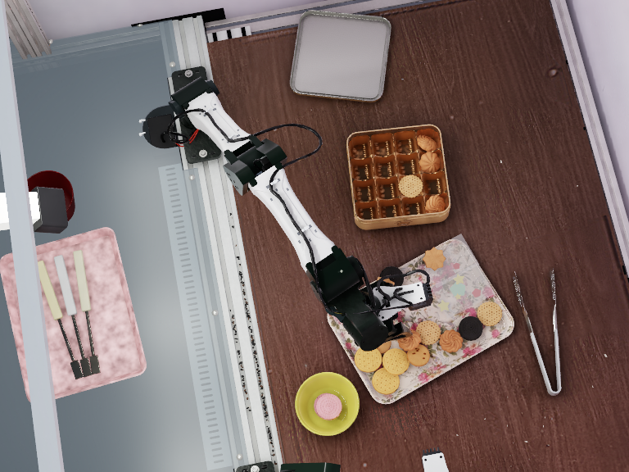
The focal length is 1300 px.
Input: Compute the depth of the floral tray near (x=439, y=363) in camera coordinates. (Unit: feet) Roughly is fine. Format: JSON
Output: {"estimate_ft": 8}
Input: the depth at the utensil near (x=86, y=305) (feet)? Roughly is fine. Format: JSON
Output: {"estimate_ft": 8}
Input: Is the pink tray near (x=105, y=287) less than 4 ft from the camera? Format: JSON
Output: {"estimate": false}
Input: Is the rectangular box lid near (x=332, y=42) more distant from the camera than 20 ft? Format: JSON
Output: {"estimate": false}
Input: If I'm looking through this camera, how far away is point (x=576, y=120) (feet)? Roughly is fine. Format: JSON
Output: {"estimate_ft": 8}
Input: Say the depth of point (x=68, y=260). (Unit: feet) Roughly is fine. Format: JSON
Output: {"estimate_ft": 8}
